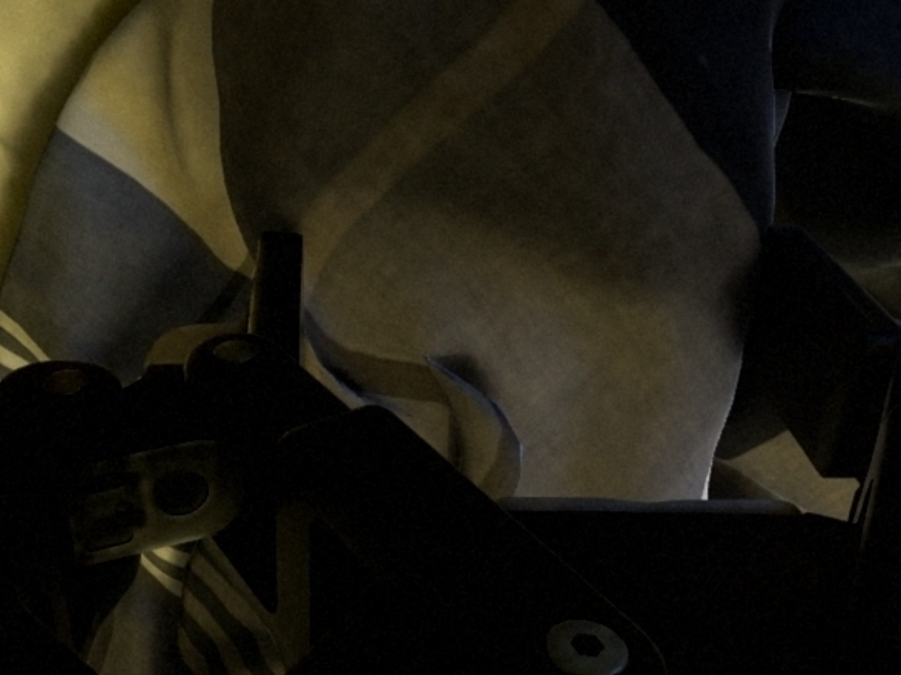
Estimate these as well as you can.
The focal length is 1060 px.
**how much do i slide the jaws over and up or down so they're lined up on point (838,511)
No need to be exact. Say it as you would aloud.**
right by three inches; down by two inches

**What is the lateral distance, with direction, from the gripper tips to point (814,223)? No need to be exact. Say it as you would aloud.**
right by two inches

